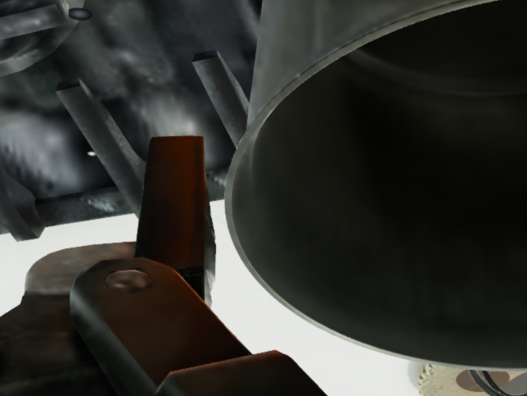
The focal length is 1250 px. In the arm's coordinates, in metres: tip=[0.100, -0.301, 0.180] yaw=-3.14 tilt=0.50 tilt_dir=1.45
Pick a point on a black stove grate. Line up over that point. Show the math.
Black stove grate: pixel (21, 204)
Where the gripper would land: above the picture
Gap right in the picture: about -0.116 m
Gap up in the picture: about -0.314 m
Picture right, in the arm's axes = (cos(yaw), sin(yaw)) = (cos(-3.14), sin(-3.14)) = (-1.000, -0.002)
Picture up, in the arm's axes = (-sin(yaw), cos(yaw)) = (0.002, -1.000)
Move = gap right * picture right + gap up * picture up = -0.116 * (-1.000, -0.002) + (-0.314) * (0.002, -1.000) = (0.115, 0.314) m
Goal = tip + move = (0.100, -0.301) + (0.115, 0.314) = (0.215, 0.013) m
Distance to move = sqrt(0.115^2 + 0.314^2) = 0.334 m
Lined up before moving (within 0.02 m)? 0.334 >= 0.02, so no
